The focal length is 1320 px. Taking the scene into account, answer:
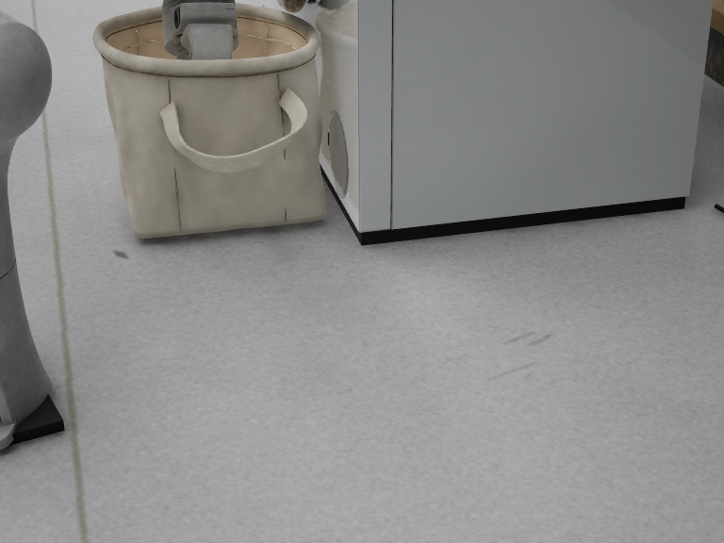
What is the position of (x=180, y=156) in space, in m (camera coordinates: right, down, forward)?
(-0.203, -0.129, 1.476)

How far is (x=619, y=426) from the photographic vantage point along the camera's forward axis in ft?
3.946

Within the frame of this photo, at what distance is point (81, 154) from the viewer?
5.840ft

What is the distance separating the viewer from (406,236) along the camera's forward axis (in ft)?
5.033

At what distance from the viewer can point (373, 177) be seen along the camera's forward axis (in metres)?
1.486

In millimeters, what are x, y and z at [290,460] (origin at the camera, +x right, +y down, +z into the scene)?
(-63, 166, 1158)

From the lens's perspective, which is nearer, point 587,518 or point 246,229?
point 587,518

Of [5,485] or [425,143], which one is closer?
[5,485]

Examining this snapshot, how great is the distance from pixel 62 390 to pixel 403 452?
34.0cm

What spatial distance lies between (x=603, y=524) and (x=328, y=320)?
16.11 inches

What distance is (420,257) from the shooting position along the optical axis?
1.504m

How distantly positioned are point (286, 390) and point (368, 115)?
353 mm

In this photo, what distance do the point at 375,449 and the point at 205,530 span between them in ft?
0.590

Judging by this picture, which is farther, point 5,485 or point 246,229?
point 246,229

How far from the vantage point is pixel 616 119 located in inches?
60.25

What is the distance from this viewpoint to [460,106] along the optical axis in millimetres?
1474

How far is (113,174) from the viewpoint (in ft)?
5.634

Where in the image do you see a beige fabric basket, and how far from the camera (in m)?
(228, 117), 1.467 m
